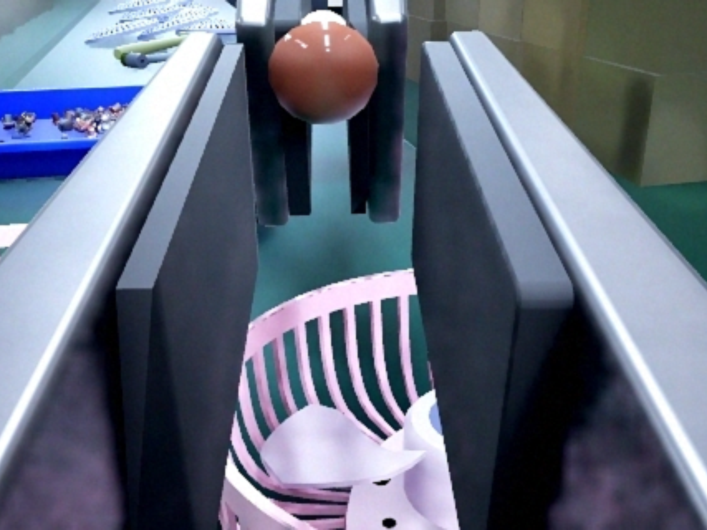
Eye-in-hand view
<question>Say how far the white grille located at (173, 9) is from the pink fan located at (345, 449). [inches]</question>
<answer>~70.3 in</answer>
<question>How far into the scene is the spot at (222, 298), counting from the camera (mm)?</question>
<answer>~67 mm</answer>
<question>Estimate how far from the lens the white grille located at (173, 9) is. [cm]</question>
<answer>~182.6 cm</answer>
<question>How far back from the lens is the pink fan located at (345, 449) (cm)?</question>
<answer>~22.7 cm</answer>
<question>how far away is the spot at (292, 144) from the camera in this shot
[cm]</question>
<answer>~9.7 cm</answer>
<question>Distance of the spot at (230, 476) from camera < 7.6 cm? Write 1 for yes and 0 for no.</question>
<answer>0</answer>
